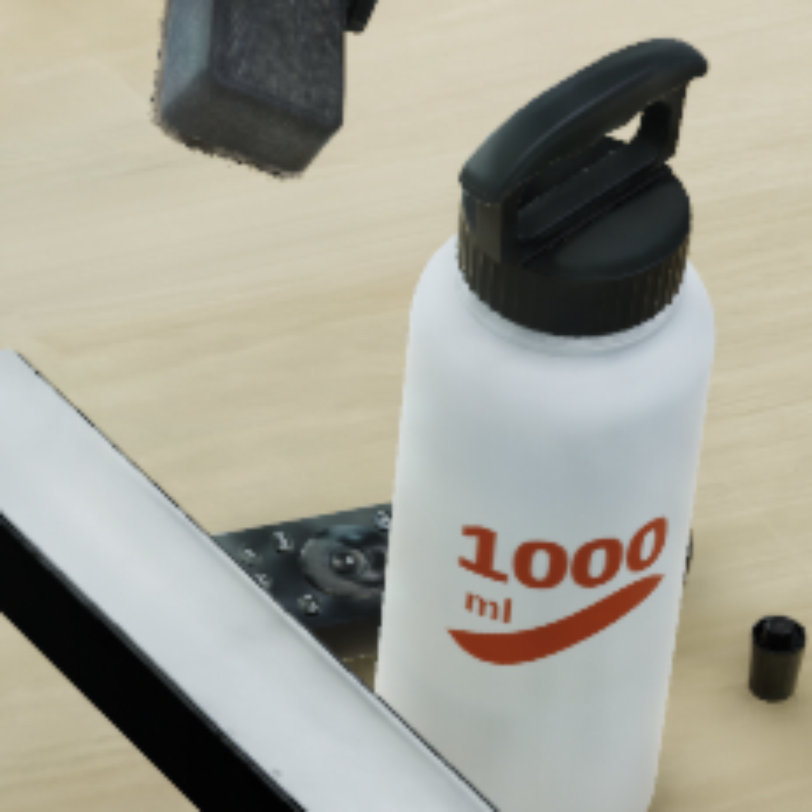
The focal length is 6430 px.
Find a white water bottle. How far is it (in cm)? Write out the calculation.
Position in the image: (558, 502)
Edges: (389, 538), (685, 570)
Size in the image = sqrt((685 - 389)^2 + (570 - 538)^2) = 298 px
Physical size ≈ 9.0 cm
Depth = focal length * physical size / size in the image = 6430 * 9.0 / 298 = 194.2 cm
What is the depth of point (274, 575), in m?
2.050
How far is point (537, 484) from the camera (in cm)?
188.6
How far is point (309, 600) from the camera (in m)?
2.041
